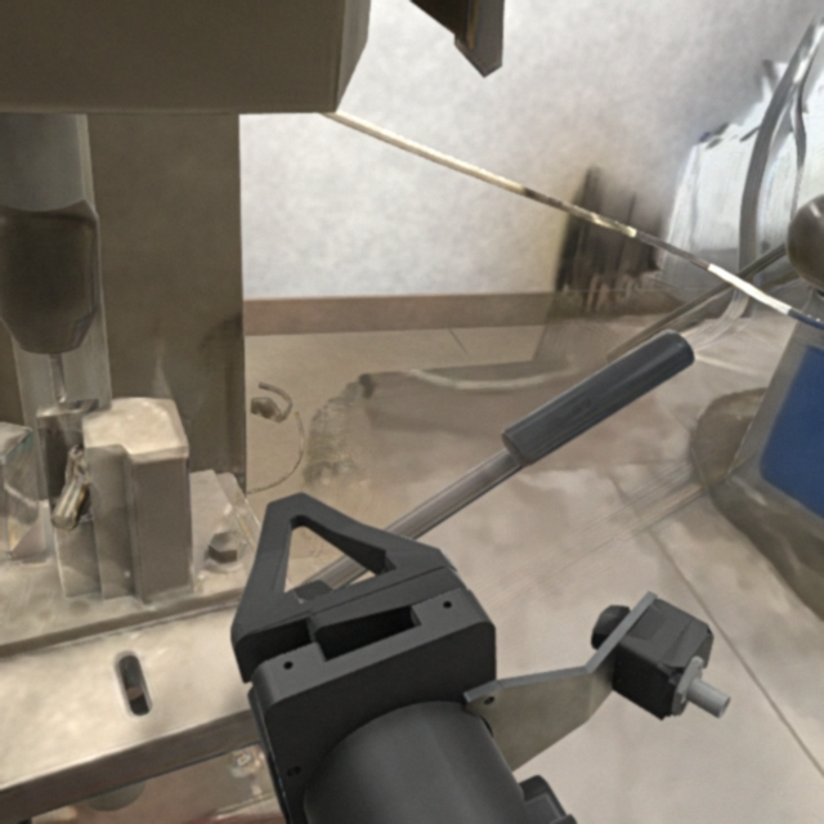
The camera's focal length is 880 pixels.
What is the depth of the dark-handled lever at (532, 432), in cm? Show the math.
Real size ~ 2.2 cm
Endpoints: (523, 417), (547, 455)
Apparent size = sqrt((547 - 523)**2 + (455 - 417)**2) = 45 px
Distance from the camera = focal length * real size / apparent size = 880 * 2.2 / 45 = 43.0 cm
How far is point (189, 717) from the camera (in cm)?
35.0
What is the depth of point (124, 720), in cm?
34.6
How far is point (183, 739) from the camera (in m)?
0.34
